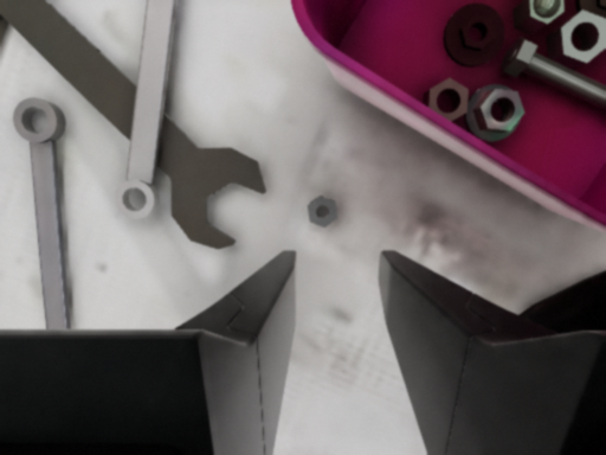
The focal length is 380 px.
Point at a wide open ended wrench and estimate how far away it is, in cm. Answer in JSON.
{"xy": [88, 62], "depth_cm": 14.9}
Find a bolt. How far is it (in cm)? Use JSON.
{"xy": [534, 65], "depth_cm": 14.1}
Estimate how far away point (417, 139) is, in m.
0.156
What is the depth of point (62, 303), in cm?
16.3
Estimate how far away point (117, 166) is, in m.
0.159
